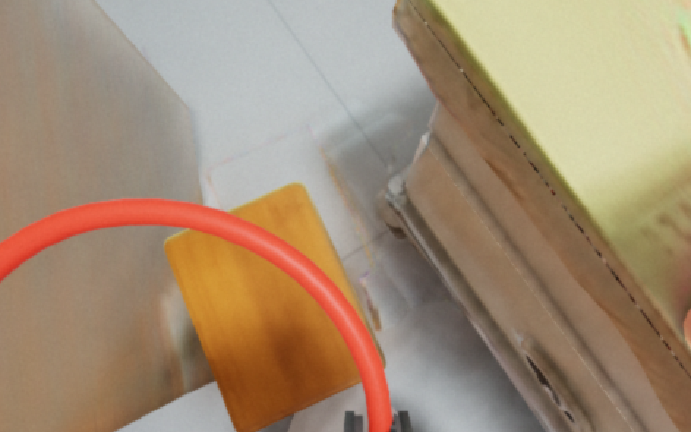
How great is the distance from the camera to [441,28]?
201mm

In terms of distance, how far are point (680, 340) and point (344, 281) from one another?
30.0 centimetres

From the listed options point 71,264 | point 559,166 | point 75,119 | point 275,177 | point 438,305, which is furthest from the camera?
point 275,177

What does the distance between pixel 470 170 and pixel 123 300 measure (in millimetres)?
372

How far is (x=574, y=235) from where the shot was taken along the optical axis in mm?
187

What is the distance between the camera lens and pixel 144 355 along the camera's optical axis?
412mm

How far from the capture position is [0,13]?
0.338 meters

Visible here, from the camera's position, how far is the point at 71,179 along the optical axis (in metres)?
0.369

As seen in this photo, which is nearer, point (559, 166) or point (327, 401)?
point (559, 166)

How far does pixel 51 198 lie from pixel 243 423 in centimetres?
28.2

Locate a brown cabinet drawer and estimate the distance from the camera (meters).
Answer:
[574,400], 0.366 meters

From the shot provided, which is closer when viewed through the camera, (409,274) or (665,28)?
(665,28)

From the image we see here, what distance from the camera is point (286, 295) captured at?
41.9 cm

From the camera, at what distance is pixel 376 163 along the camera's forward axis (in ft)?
2.291

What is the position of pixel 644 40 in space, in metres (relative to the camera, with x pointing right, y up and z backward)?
(0.144, 0.083, -0.190)

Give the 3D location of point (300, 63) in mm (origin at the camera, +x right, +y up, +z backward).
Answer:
(-82, 278, -750)

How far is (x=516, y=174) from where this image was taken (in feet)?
0.666

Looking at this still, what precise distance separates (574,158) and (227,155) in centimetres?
63.3
